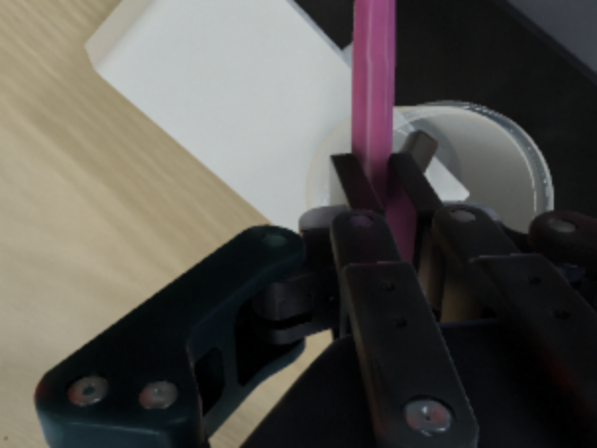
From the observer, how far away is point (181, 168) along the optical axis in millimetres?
321

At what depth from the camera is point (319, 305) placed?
12.4 centimetres

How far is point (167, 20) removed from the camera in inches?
9.63

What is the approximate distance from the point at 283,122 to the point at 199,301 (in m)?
0.178

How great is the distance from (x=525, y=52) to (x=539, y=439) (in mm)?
1203

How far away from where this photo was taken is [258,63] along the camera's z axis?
0.848 ft

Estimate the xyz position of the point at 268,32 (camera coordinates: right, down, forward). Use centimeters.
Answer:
(-1.4, -8.0, 25.5)

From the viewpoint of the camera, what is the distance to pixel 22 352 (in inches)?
13.04

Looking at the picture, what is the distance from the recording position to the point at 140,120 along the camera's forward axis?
1.011ft

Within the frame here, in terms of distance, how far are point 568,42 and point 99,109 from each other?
26.9cm

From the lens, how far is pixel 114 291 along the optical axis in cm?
33.3

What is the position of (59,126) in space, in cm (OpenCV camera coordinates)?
(-12.0, -4.8, 29.9)

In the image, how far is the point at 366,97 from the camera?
0.514 feet

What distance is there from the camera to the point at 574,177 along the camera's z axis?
4.187 feet

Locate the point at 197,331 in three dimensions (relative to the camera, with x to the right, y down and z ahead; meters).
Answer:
(-0.017, 0.017, 0.098)
